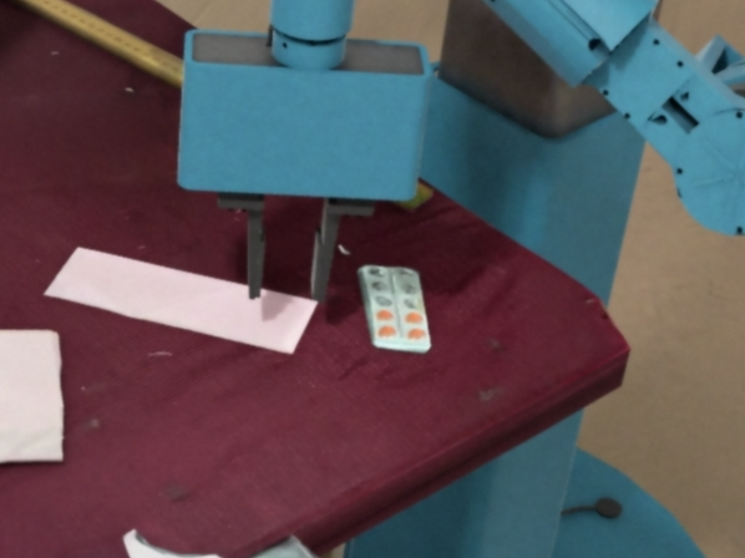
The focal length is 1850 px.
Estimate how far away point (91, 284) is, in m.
1.19
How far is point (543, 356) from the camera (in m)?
1.18
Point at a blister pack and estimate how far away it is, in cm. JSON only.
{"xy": [388, 316], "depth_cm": 119.0}
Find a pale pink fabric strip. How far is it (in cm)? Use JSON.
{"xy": [122, 282], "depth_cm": 119.3}
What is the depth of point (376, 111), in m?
1.07
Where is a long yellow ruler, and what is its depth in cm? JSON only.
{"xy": [156, 67], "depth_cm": 142.5}
